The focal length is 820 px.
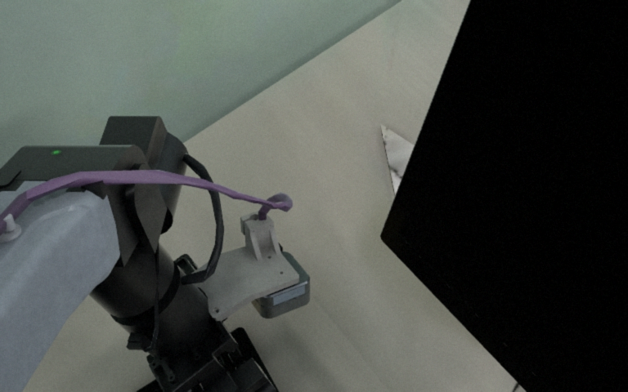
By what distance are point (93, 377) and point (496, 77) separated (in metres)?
0.45

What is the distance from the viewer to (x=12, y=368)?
35.7cm

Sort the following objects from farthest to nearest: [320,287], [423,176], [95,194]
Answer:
[320,287] → [423,176] → [95,194]

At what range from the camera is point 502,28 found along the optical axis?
0.47 m

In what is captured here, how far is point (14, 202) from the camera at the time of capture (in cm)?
39.9

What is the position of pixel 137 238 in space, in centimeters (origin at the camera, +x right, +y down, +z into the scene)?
(-10.5, 2.5, 48.6)

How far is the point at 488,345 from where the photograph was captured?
594 mm

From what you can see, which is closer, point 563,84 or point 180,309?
point 563,84

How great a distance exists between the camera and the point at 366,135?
31.96 inches

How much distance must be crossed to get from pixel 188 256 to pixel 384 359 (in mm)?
191

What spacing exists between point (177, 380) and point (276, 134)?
0.33m

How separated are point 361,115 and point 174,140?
0.28 meters

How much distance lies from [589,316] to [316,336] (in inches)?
10.83

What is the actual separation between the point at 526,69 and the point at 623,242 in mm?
113

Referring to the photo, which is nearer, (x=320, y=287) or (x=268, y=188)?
(x=320, y=287)

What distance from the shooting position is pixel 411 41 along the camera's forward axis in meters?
0.86

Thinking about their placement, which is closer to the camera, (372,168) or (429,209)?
(429,209)

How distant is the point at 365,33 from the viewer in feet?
2.87

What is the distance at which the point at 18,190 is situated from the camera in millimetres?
434

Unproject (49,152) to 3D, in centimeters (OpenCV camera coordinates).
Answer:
(-15.3, -2.5, 47.1)

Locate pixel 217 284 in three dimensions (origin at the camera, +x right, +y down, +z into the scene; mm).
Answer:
(-71, 65, 599)

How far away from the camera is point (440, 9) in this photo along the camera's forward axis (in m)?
0.88

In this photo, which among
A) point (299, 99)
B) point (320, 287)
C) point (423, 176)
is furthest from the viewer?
point (299, 99)
